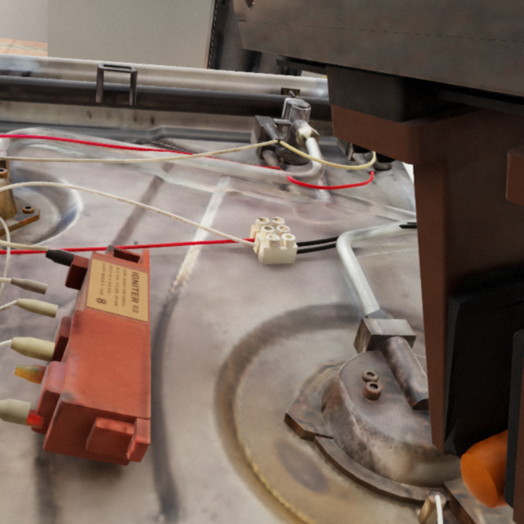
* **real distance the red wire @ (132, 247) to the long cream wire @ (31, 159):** 0.076 m.
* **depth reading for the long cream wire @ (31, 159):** 0.329 m.
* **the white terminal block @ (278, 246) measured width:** 0.020 m.
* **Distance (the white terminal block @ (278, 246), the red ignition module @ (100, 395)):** 0.141 m.
